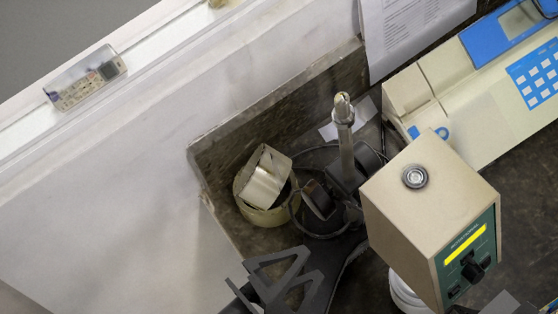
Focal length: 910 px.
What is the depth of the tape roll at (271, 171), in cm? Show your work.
Actual size ≈ 8.4 cm
Edges: (248, 203), (278, 151)
Size in pixels = sqrt((278 - 248)^2 + (203 - 151)^2) = 60 px
Depth = focal length * actual size / size in pixels = 910 * 8.4 / 60 = 127.4 cm
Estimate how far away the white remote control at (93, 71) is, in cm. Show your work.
Actual size ≈ 9.4 cm
Edges: (50, 101), (119, 55)
Size in pixels = sqrt((119 - 50)^2 + (101 - 55)^2) = 83 px
Depth = focal length * actual size / size in pixels = 910 * 9.4 / 83 = 103.1 cm
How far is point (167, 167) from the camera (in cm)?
126.8
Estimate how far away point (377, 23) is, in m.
1.247
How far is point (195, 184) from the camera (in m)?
1.364
